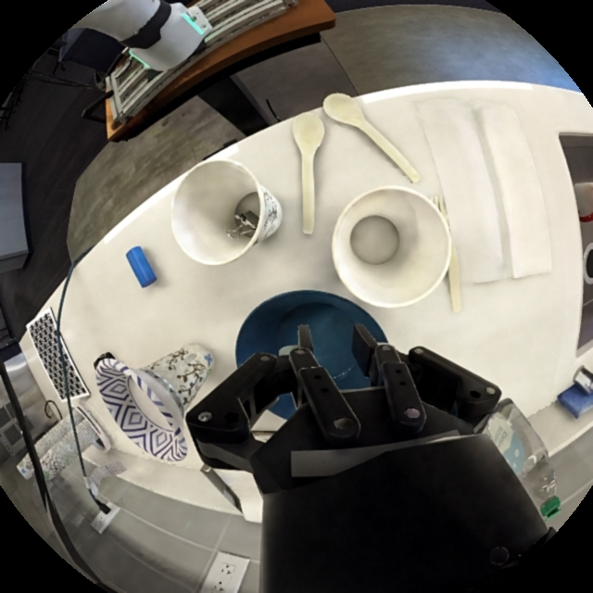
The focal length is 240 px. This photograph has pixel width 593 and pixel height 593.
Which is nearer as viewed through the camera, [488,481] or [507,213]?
[488,481]

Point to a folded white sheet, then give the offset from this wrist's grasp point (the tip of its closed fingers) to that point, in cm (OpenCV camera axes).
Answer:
[503, 162], offset (23.9, -19.9, 2.2)

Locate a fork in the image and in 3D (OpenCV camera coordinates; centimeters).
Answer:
[455, 286], at (19.6, -1.2, 25.5)

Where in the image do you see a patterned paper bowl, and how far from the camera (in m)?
[121, 388], 0.247 m

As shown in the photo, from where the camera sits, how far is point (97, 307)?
39.8cm

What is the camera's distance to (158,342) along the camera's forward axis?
0.377m

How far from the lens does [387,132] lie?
0.226m

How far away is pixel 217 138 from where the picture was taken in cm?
106.1

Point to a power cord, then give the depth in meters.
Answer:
(108, 471), 0.408 meters

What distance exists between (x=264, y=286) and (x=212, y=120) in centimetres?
127.1

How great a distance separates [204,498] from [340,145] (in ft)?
2.311

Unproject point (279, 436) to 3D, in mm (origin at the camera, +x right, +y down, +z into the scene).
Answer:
(-6, 47, 72)

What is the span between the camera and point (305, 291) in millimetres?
229

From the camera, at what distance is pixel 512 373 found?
0.877ft

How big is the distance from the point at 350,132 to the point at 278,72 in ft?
3.954

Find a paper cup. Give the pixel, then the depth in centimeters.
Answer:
(201,193), 20.6 centimeters

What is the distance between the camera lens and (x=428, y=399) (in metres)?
0.111

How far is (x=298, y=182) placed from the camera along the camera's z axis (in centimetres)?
26.5

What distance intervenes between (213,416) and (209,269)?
270mm

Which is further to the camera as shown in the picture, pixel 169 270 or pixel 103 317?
pixel 103 317

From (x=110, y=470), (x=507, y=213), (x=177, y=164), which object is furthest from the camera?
(x=177, y=164)

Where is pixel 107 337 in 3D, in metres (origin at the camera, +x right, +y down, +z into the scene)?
(-0.419, 0.091, 0.416)
